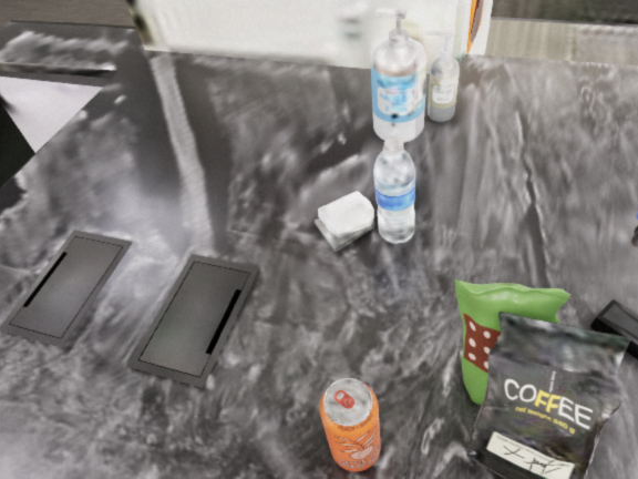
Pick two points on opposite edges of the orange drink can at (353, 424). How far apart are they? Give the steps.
True span ≈ 6.2 cm
Opposite edges: (323, 426), (378, 423)
Span in pixels = √((378 − 323)² + (426 − 423)²) = 55 px
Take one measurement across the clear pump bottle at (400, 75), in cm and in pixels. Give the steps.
True span ≈ 10.1 cm
Opposite edges: (371, 75), (426, 75)
Span in pixels = 426 − 371 = 55 px
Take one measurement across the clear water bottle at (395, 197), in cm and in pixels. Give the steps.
True span ≈ 6.2 cm
Opposite edges: (375, 197), (415, 197)
Span in pixels = 415 − 375 = 40 px
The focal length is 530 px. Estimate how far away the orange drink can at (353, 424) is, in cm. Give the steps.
Depth = focal length × true span / span in pixels = 530 × 6.2 / 55 = 59.7 cm
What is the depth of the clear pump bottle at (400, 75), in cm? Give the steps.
Depth = focal length × true span / span in pixels = 530 × 10.1 / 55 = 97.3 cm
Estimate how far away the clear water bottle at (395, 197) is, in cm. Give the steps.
Depth = focal length × true span / span in pixels = 530 × 6.2 / 40 = 82.2 cm
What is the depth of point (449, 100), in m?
1.054
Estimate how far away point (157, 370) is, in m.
0.808
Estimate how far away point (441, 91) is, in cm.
103.8
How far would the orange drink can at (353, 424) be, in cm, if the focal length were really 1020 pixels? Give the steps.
Depth = focal length × true span / span in pixels = 1020 × 6.2 / 55 = 115.0 cm
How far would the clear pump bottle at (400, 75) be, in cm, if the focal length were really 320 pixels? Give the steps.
Depth = focal length × true span / span in pixels = 320 × 10.1 / 55 = 58.8 cm
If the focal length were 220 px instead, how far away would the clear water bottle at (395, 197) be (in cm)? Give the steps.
Depth = focal length × true span / span in pixels = 220 × 6.2 / 40 = 34.1 cm
